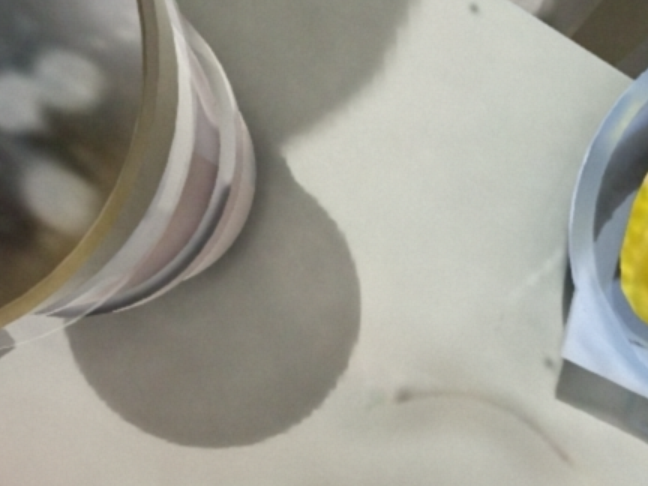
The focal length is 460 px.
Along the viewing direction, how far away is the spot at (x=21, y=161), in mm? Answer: 97 mm
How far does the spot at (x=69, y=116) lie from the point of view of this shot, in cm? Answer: 9.7 cm
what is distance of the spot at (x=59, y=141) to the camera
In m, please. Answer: 0.097 m
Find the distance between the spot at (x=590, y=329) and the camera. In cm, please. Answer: 12.0 cm
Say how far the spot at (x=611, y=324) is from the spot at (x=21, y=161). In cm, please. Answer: 14.4 cm
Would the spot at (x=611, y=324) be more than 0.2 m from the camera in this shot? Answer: nope
